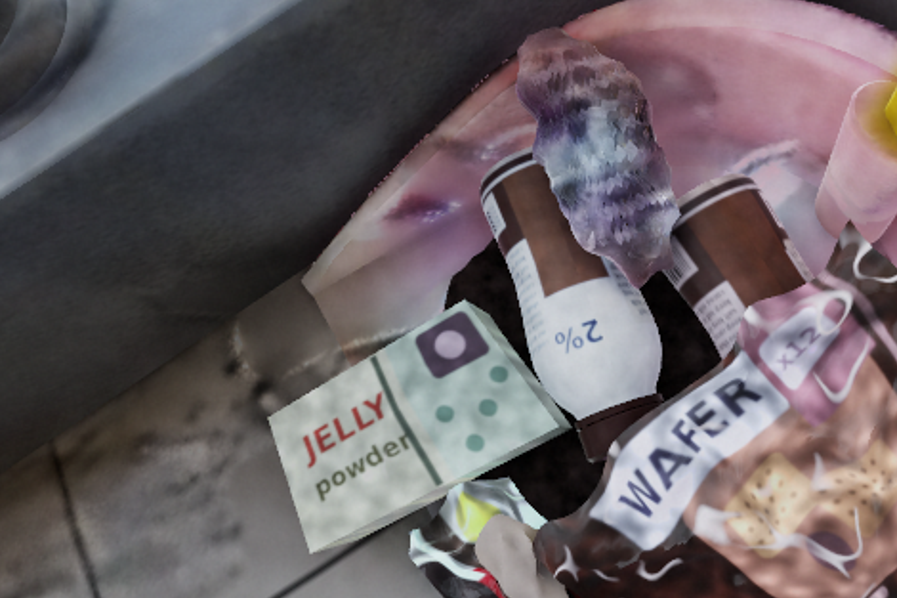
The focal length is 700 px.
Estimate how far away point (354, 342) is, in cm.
35.2
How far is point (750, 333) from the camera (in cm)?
24.9
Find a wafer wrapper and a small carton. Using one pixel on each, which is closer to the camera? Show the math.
Wafer wrapper: at (840, 405), depth ≈ 23.9 cm
Small carton: at (365, 467), depth ≈ 28.7 cm
Comparison: 23.9 < 28.7
Closer to the camera: wafer wrapper
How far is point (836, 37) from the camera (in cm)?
26.1
